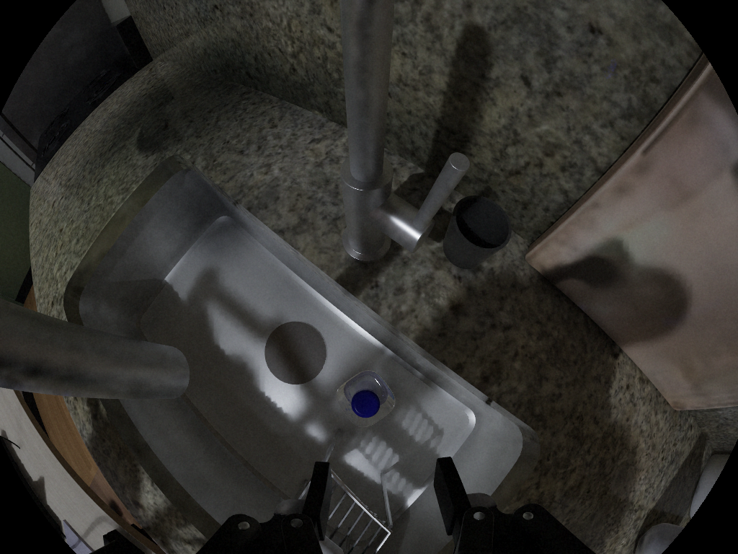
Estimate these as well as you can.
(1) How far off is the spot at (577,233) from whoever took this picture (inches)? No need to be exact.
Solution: 8 inches from the camera.
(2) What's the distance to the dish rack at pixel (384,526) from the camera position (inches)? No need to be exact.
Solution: It's about 8 inches away.
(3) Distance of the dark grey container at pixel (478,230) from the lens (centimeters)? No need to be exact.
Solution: The depth is 28 centimeters.
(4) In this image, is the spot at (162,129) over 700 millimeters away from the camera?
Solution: No
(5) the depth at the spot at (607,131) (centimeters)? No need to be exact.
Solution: It's 13 centimeters away.
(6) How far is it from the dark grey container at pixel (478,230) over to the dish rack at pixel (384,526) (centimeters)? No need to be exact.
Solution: Approximately 34 centimeters.
